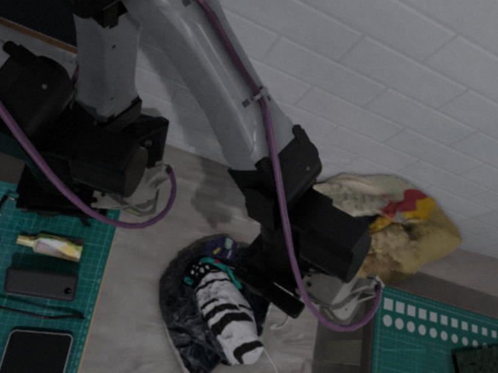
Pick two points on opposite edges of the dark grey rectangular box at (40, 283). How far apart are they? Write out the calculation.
True size ~ 3.5 cm
Edge pixels: (39, 298), (42, 270)
Size in the image = sqrt((42 - 39)**2 + (298 - 270)**2) = 28 px
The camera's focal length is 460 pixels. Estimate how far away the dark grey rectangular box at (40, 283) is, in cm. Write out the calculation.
Distance from the camera = focal length * true size / size in the image = 460 * 3.5 / 28 = 57.5 cm
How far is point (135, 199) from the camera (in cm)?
55.2
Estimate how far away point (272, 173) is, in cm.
42.2
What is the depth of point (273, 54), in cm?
70.2
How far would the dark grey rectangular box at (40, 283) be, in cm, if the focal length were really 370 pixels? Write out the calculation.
Distance from the camera = focal length * true size / size in the image = 370 * 3.5 / 28 = 46.2 cm
